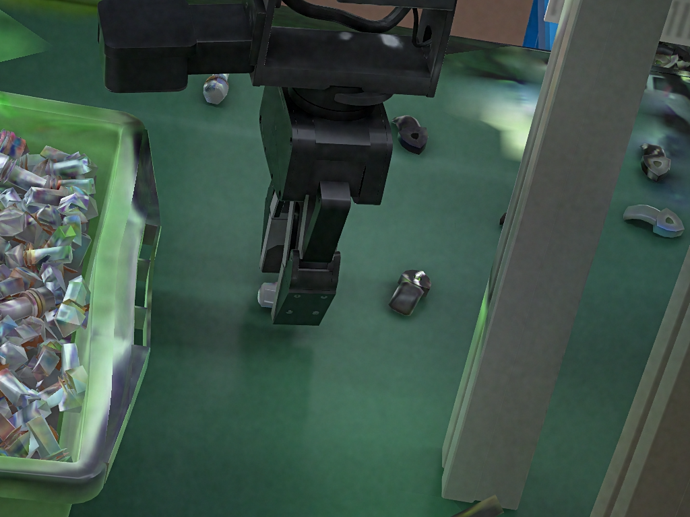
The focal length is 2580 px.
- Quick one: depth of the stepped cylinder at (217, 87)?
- 157 centimeters
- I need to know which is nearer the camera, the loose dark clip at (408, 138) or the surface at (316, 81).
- the surface at (316, 81)
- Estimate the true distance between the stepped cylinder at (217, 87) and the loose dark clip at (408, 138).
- 12 centimeters
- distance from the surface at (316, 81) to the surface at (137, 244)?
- 13 centimeters
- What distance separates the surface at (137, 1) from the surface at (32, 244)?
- 14 centimeters
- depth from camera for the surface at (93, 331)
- 121 centimeters
